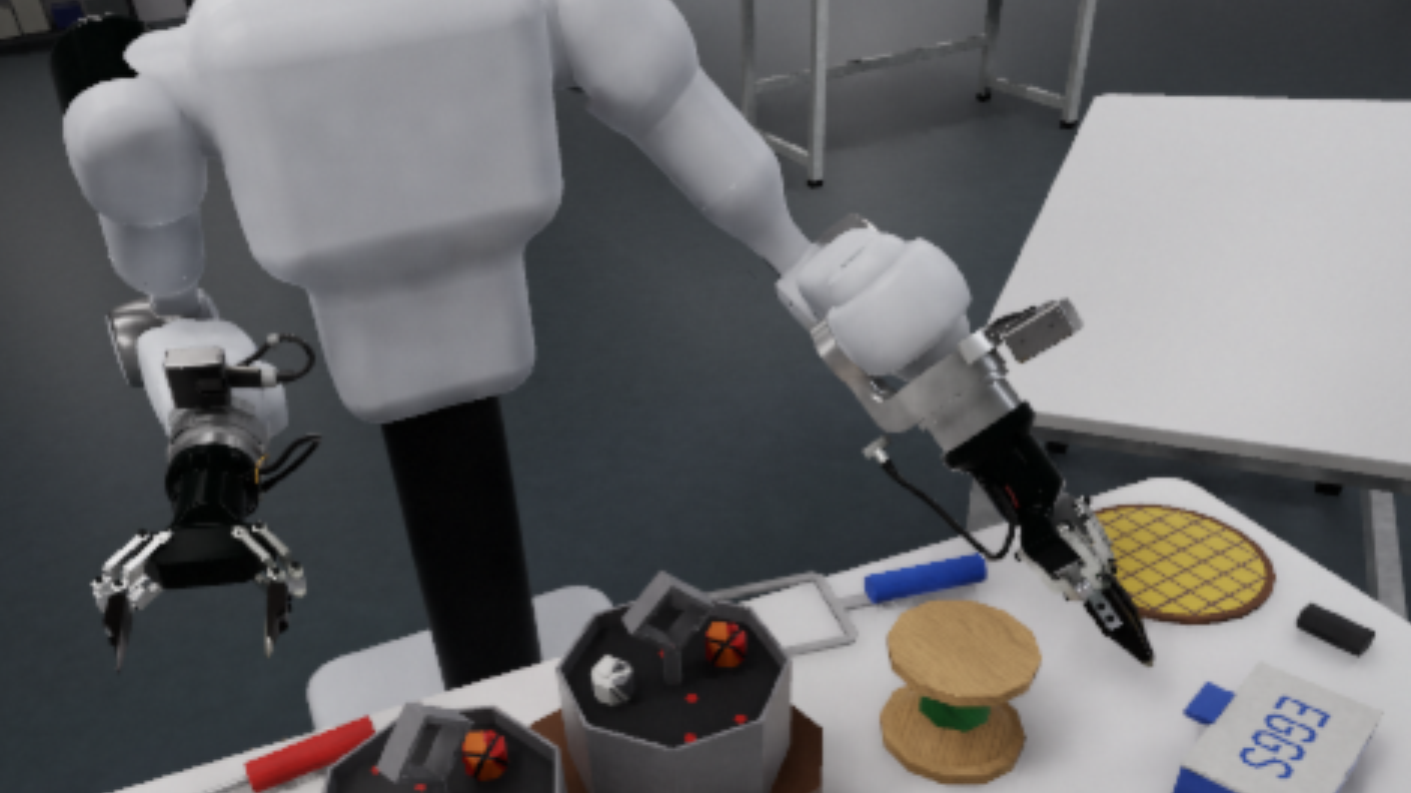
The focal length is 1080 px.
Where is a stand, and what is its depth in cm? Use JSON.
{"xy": [974, 722], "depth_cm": 73.5}
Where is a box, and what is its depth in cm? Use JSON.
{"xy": [1283, 779], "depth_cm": 67.2}
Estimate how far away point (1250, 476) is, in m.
2.20
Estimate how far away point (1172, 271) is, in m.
1.35
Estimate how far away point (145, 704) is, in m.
1.96
